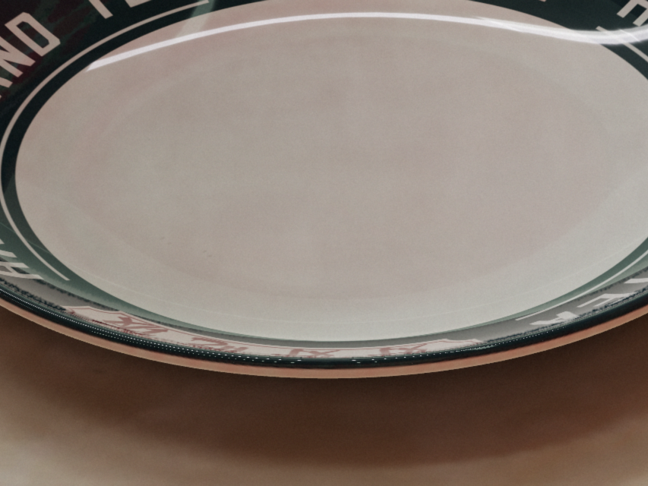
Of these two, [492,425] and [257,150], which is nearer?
[492,425]

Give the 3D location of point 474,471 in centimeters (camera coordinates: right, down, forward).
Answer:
(2.6, 4.0, 53.2)

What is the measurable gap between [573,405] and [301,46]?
0.13 meters

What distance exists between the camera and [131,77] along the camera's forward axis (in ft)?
2.09

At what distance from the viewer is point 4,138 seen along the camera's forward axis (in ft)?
2.01

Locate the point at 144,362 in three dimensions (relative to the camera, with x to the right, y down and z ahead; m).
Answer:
(-0.033, 0.022, 0.563)

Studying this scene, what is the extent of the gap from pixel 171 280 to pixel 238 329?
24 millimetres

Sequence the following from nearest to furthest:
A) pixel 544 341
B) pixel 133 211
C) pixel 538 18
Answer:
pixel 544 341
pixel 133 211
pixel 538 18

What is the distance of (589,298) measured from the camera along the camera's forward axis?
555 mm

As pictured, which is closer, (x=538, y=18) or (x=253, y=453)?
(x=253, y=453)

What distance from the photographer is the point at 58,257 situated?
1.895 ft

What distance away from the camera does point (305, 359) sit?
1.728 feet

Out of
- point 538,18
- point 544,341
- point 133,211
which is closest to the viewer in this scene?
point 544,341

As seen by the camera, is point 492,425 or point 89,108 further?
point 89,108

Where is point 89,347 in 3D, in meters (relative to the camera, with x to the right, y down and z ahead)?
(-0.043, 0.019, 0.567)

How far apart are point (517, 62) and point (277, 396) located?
0.12m

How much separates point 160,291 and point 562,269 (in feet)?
0.24

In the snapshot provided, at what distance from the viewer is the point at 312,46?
64.7 cm

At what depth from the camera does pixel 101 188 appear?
60.2cm

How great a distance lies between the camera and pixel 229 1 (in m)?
0.66

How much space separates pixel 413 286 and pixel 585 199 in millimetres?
44

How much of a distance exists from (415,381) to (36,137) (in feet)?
0.35

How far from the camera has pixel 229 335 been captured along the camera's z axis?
1.813ft
